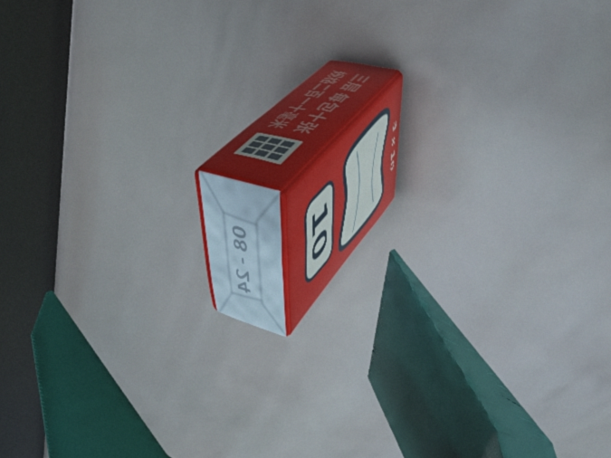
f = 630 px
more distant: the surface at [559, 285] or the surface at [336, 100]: the surface at [559, 285]
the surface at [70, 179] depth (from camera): 31.9 cm
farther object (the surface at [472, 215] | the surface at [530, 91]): the surface at [472, 215]
